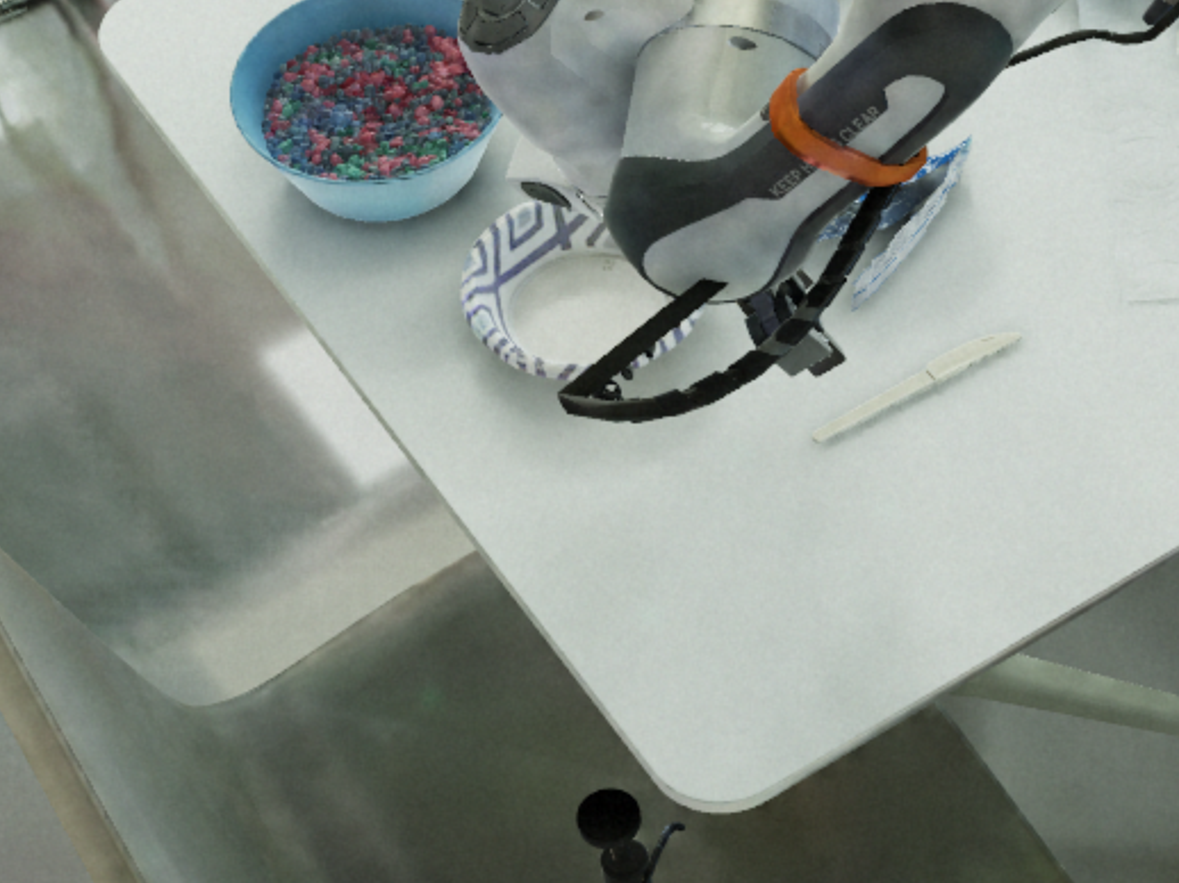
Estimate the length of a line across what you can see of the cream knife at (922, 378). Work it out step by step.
Real size: about 14.2 cm
Endpoints: (812, 439), (1008, 332)
Apparent size = sqrt((1008 - 812)^2 + (439 - 332)^2) = 223 px
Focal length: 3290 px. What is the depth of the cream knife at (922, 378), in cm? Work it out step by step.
Distance = focal length * real size / apparent size = 3290 * 14.2 / 223 = 209.5 cm
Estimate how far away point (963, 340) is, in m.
2.013
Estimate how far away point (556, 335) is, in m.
2.008
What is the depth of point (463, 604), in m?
2.261
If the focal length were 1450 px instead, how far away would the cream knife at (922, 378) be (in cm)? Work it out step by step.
Distance = focal length * real size / apparent size = 1450 * 14.2 / 223 = 92.3 cm
